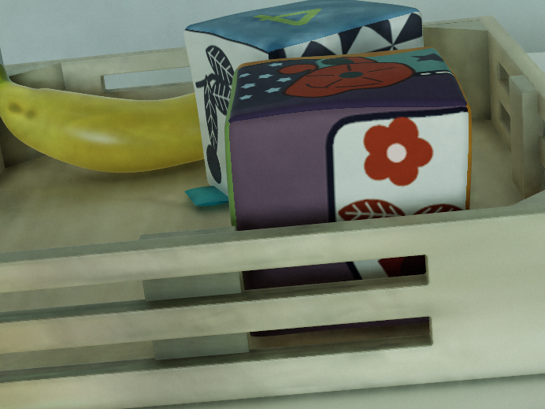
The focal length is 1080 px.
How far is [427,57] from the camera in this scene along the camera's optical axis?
381mm

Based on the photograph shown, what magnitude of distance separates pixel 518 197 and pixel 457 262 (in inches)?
6.07

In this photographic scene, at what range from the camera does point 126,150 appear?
53.6 centimetres

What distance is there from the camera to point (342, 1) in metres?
0.503

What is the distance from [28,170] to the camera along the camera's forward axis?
58.1cm

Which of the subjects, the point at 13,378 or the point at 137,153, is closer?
the point at 13,378

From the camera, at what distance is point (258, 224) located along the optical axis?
0.348 meters

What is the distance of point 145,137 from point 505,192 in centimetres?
18.0

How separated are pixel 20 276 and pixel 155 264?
0.041 metres

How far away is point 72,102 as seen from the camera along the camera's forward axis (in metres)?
0.540

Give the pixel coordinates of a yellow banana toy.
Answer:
(37, 117)

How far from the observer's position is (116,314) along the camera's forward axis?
0.328m

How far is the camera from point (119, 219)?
0.492m

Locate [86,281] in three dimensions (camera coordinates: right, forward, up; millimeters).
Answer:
(-56, 324, -23)

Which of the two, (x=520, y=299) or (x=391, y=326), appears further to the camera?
(x=391, y=326)

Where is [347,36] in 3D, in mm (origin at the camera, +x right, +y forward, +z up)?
(31, 447, 69)

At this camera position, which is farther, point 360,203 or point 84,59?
point 84,59

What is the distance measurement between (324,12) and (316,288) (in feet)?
0.606
